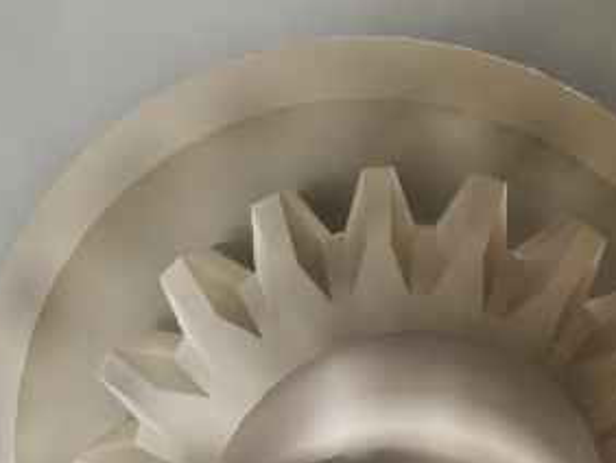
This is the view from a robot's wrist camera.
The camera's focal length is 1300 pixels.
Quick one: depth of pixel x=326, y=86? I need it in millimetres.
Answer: The depth is 116 mm.
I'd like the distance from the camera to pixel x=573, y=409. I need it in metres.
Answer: Close to 0.100 m.
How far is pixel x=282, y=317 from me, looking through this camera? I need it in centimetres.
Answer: Close to 10.1 cm.
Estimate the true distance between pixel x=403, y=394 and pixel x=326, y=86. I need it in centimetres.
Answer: Around 3.5 cm.
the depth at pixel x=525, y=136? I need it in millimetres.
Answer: I'd estimate 115 mm.
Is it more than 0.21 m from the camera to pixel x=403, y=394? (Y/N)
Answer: N
